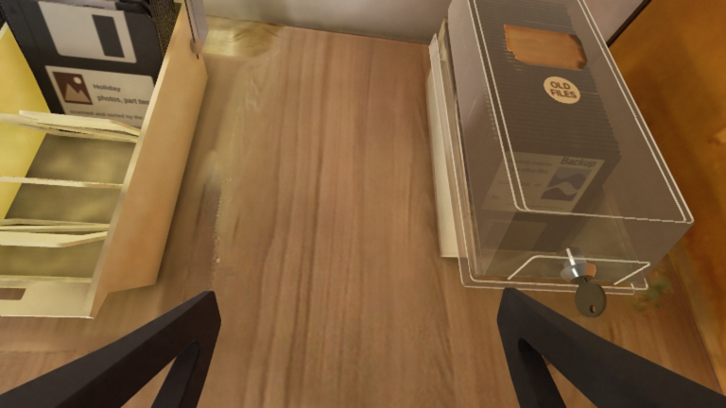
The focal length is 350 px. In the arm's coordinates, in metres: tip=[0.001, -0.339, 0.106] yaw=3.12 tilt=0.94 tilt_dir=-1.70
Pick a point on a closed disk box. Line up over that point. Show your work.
Closed disk box: pixel (539, 192)
Where the gripper would land: (330, 345)
Gap right in the image ≈ 0.105 m
Gap up in the image ≈ 0.070 m
Image right, in the arm's axes = (cos(yaw), sin(yaw)) = (cos(3.12), sin(3.12)) = (-1.000, 0.022)
Image up, in the arm's axes = (-sin(yaw), cos(yaw)) = (-0.022, -1.000)
Move = gap right × image right + gap up × image up = 0.105 × (-1.000, 0.022) + 0.070 × (-0.022, -1.000) = (-0.107, -0.068) m
Goal = tip + move = (0.001, -0.339) + (-0.107, -0.068) = (-0.106, -0.407) m
Distance to move = √((-0.107)² + (-0.068)²) = 0.127 m
Already lined up (within 0.02 m)? 0.127 ≥ 0.02, so no
